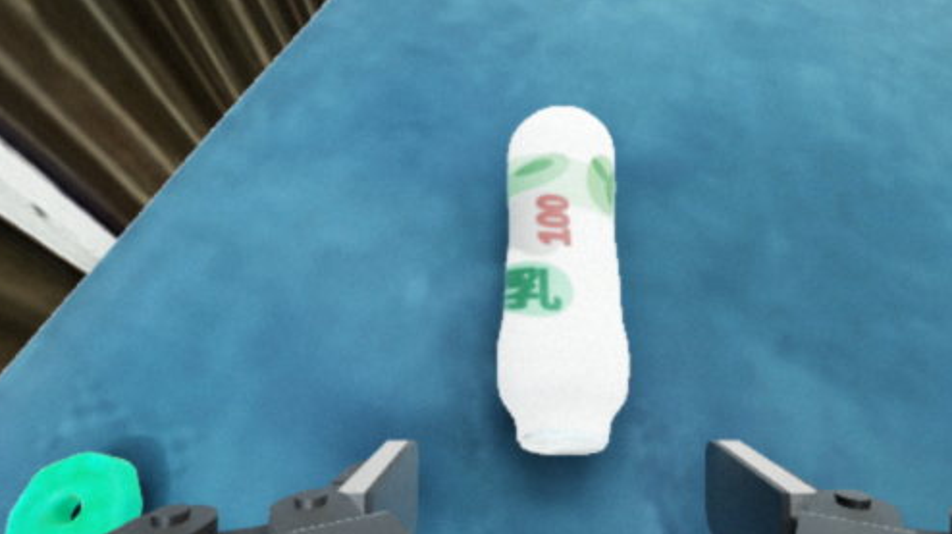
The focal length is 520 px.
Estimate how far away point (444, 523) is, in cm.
14.3
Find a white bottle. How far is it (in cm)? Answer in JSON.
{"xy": [555, 361], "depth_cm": 12.6}
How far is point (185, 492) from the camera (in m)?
0.147
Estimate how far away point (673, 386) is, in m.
0.162
